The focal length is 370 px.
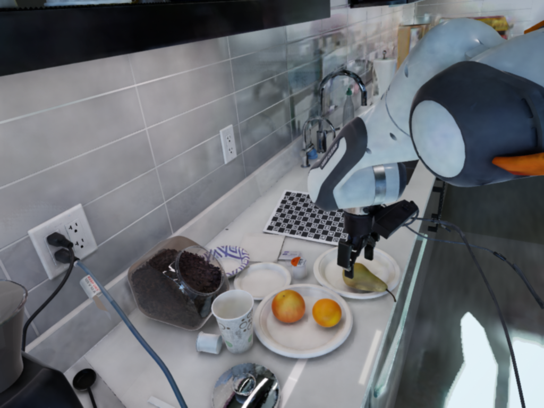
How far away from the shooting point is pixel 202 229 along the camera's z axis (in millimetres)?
1142

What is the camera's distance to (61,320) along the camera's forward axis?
0.780 meters

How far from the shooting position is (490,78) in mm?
269

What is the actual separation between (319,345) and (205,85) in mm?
767

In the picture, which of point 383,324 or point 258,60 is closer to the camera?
point 383,324

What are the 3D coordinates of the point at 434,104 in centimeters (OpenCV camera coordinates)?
(12.8, -7.9, 29.4)

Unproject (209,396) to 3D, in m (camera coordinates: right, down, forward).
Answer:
(-0.120, 0.367, 0.712)

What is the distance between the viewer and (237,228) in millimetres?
1249

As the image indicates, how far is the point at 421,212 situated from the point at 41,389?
110.5 cm

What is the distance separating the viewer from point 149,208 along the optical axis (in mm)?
960

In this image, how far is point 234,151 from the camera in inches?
49.18

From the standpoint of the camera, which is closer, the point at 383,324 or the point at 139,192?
the point at 383,324

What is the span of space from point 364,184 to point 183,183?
57.6cm

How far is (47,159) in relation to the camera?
708 mm

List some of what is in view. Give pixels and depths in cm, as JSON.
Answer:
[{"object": "patterned paper cup", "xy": [237, 334], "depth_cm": 75.7}, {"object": "orange", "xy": [285, 299], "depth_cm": 84.6}, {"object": "green pear", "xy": [375, 283], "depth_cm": 88.6}, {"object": "jar", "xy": [178, 266], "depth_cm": 78.4}]

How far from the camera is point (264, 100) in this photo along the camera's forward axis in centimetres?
140.0

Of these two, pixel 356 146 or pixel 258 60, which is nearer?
pixel 356 146

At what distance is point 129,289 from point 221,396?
37.4cm
